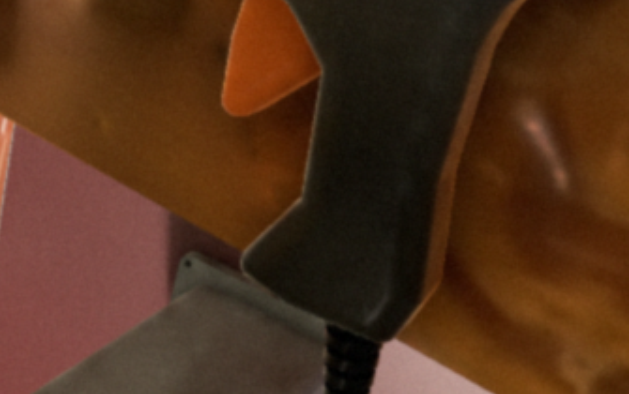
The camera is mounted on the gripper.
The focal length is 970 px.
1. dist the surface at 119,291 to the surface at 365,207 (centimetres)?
74.8 cm
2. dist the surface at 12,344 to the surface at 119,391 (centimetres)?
33.7 cm
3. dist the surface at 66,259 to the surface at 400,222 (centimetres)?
77.9 cm
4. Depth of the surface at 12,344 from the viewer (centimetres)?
94.3 cm
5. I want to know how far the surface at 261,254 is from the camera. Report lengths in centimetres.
15.6 cm
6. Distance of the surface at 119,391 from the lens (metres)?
0.649 m
